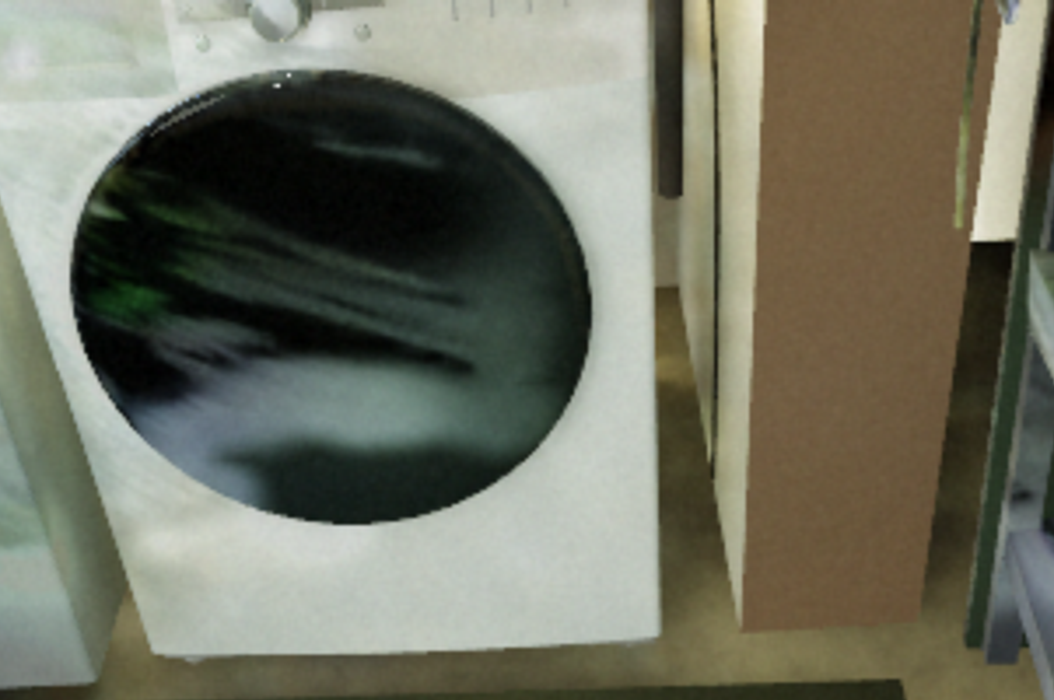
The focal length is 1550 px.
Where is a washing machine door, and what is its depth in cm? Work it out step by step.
Position in the image: (278, 302)
Opposite edges: (70, 297), (590, 297)
Span in pixels = 590 − 70 = 520 px
Real span ≈ 55.5 cm
Distance = focal length × real span / span in pixels = 1550 × 55.5 / 520 = 165.4 cm
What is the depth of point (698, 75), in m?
2.183
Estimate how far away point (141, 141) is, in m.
1.534
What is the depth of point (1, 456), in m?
1.876
